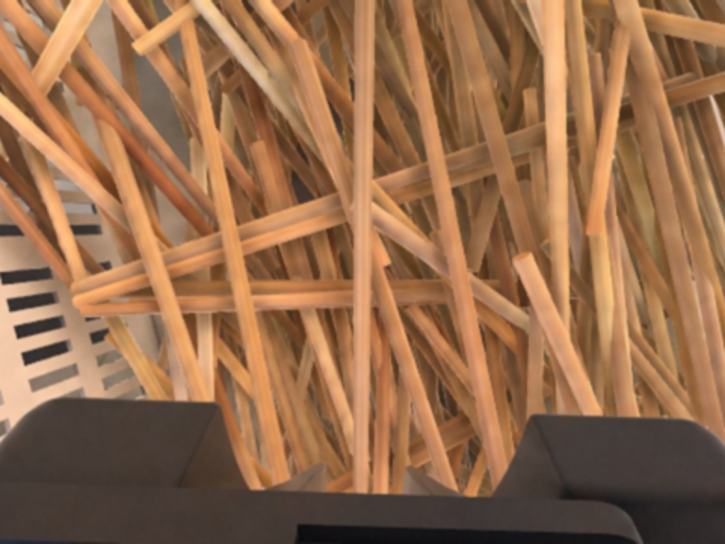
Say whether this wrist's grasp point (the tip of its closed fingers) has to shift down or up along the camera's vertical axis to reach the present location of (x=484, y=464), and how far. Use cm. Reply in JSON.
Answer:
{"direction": "down", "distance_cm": 2.6}

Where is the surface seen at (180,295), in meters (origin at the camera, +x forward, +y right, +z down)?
(0.206, -0.075, 0.010)

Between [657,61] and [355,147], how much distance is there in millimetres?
124

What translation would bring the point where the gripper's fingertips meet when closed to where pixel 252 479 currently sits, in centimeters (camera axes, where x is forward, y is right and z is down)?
(6.7, -5.0, 2.9)

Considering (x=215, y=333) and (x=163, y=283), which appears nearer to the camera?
(x=163, y=283)

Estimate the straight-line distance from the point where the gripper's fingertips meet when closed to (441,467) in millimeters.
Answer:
45

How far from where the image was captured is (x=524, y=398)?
0.22 meters

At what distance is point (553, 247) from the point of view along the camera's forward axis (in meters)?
0.17

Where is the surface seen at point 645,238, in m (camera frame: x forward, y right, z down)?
(0.221, 0.129, -0.015)

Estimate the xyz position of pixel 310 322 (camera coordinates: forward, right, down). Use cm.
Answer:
(21.6, -2.3, 2.2)

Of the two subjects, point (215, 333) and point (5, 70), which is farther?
point (215, 333)

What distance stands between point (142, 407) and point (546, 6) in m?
0.15

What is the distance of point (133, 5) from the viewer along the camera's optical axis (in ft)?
0.65

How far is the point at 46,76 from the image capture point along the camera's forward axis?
17.2cm

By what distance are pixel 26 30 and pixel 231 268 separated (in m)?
0.10

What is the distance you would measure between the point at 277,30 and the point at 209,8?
0.081 ft

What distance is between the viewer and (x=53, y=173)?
254mm

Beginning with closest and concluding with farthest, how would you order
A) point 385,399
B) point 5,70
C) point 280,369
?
1. point 5,70
2. point 385,399
3. point 280,369

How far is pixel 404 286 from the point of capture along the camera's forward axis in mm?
213

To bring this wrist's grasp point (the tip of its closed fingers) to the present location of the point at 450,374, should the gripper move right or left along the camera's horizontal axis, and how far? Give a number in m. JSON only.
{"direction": "right", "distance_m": 0.039}

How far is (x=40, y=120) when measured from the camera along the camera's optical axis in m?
0.18

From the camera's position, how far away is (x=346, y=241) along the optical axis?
0.733 ft

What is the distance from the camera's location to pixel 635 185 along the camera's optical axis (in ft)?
0.72

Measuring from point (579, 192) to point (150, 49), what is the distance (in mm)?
180

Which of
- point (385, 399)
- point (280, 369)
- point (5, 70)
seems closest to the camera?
point (5, 70)

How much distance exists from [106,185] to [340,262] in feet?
0.33
